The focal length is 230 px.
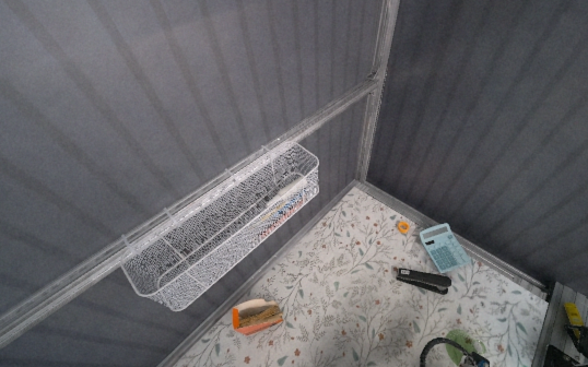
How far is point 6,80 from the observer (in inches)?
9.42

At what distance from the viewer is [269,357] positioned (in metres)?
0.653

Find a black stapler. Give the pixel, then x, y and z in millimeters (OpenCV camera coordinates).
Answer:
(412,275), at (377, 289, 692)

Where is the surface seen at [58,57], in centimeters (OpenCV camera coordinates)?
(-24.1, -13.0, 25.3)

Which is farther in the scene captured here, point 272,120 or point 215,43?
point 272,120

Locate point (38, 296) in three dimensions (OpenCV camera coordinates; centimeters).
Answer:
(-37.9, 17.0, 36.9)

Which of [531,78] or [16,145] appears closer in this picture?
[16,145]

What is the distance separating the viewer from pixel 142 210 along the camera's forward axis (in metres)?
0.415

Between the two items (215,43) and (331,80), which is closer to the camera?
(215,43)

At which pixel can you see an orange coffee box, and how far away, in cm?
(244,309), 68.4 cm

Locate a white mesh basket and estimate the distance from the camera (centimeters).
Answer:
[131,250], 39.8 centimeters

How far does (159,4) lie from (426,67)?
61.0 centimetres

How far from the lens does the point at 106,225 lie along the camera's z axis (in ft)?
1.269

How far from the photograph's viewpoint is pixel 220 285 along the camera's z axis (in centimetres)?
72.9

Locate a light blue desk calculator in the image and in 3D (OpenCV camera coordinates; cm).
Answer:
[447,247], at (53.7, 22.1, 75.6)

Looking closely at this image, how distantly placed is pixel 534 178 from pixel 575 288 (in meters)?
0.419

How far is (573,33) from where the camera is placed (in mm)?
376

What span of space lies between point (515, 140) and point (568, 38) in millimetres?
221

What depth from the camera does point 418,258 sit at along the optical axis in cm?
76.8

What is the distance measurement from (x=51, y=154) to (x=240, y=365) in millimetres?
667

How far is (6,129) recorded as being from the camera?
10.15 inches
